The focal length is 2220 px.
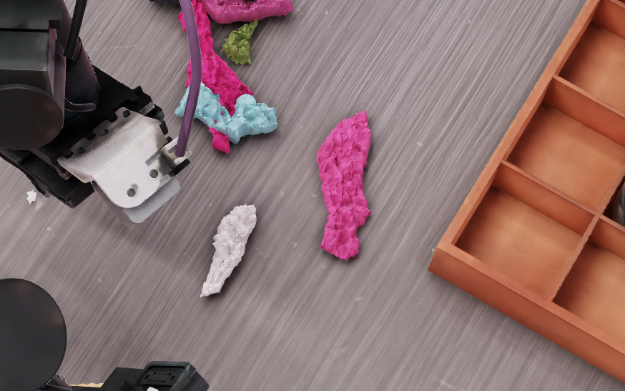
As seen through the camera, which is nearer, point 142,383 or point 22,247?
point 142,383

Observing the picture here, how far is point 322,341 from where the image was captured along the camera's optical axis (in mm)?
1634

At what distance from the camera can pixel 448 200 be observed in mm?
1690

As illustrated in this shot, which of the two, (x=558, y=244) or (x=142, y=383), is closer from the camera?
(x=142, y=383)

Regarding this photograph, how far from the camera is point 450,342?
1643mm

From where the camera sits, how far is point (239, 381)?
1.615 metres

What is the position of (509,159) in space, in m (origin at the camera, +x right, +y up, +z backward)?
(0.151, 0.028, -1.704)

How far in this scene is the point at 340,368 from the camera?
1.627 meters

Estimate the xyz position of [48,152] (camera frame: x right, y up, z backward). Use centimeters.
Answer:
(-17.3, 2.8, -145.7)

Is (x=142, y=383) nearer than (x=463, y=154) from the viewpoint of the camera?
Yes

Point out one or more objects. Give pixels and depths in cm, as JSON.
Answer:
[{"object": "light blue paper scrap", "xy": [252, 115], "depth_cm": 168.1}, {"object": "green paper scrap", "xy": [238, 48], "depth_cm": 171.6}, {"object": "white paper scrap", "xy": [246, 219], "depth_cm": 165.2}, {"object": "bright pink long paper scrap", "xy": [347, 212], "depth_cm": 166.2}]

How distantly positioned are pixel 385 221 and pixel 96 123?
29.8 cm

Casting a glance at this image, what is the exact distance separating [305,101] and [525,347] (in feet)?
0.835

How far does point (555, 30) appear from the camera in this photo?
1759 millimetres

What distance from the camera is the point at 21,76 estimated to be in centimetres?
134.1

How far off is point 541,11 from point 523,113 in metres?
0.127

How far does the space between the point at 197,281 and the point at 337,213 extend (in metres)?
0.118

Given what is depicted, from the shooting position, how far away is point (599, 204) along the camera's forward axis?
5.564 ft
